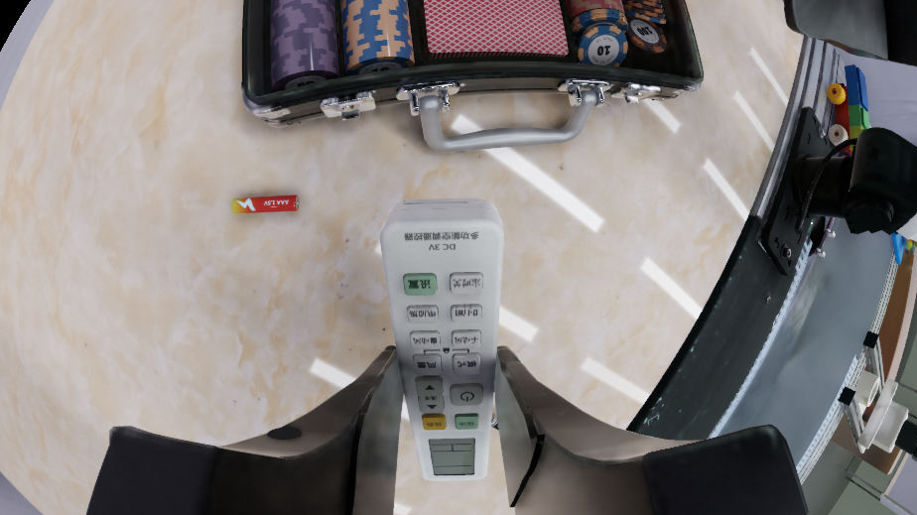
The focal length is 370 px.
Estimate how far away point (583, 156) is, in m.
0.23
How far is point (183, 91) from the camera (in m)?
0.17
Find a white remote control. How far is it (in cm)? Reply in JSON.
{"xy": [441, 370], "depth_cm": 12.9}
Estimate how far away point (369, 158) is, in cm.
20.7
